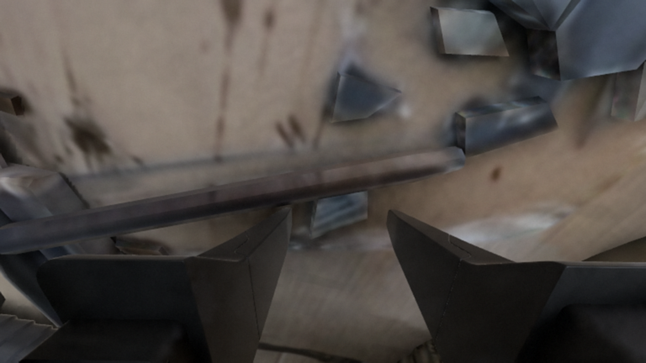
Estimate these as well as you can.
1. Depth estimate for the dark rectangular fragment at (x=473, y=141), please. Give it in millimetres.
The dark rectangular fragment at (x=473, y=141) sits about 94 millimetres away.
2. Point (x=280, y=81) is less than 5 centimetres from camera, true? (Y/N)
N
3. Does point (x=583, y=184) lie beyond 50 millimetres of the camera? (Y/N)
Y
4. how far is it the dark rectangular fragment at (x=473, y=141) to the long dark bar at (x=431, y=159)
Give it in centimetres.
About 2.4 centimetres, straight-line.
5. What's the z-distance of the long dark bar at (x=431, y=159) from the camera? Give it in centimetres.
9.1 centimetres, roughly.
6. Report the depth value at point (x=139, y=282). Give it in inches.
Somewhere near 1.4 inches.
